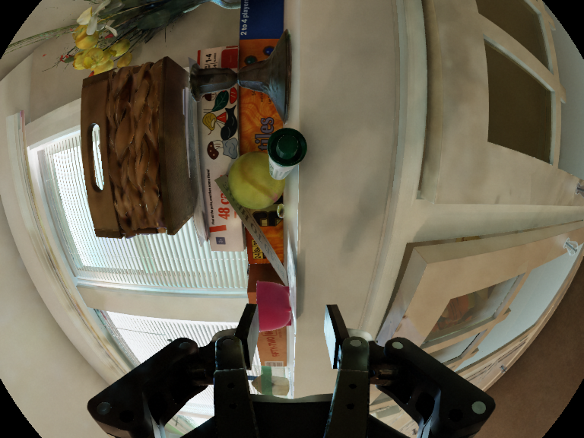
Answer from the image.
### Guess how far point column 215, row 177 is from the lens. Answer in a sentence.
The camera is 26.7 centimetres from point column 215, row 177.

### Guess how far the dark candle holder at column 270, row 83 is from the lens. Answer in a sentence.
The camera is 17.4 centimetres from the dark candle holder at column 270, row 83.

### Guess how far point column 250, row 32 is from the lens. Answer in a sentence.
The camera is 20.4 centimetres from point column 250, row 32.

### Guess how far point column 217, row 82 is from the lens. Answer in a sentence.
The camera is 17.5 centimetres from point column 217, row 82.

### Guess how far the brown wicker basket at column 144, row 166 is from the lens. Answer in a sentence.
The camera is 19.1 centimetres from the brown wicker basket at column 144, row 166.

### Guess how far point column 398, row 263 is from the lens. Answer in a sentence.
The camera is 20.5 centimetres from point column 398, row 263.

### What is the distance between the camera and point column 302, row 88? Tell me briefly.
About 11.5 centimetres from the camera.

